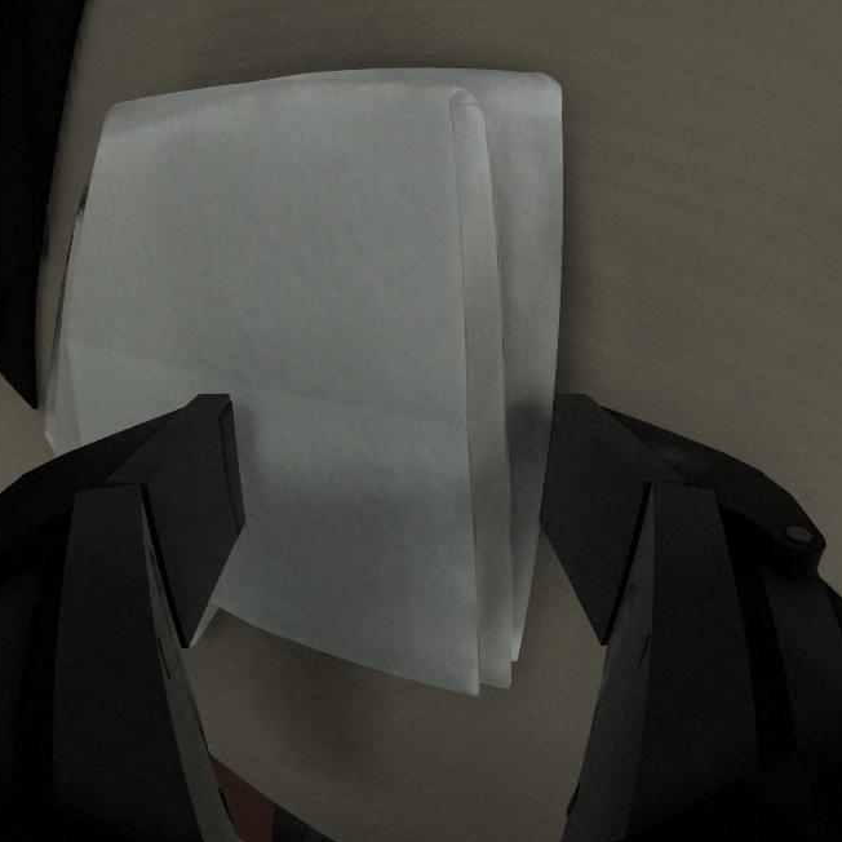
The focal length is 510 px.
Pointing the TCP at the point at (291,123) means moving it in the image up.
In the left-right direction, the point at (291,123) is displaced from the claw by 2.5 centimetres to the left.
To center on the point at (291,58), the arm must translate left.
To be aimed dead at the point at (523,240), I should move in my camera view up.
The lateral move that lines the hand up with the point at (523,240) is 3.0 centimetres to the right.
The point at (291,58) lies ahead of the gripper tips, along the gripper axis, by 7.2 centimetres.
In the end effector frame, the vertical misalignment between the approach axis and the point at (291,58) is 10.1 centimetres up.
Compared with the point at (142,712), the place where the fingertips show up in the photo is higher.
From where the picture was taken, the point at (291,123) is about 11.5 centimetres away.
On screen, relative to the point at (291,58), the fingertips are lower.
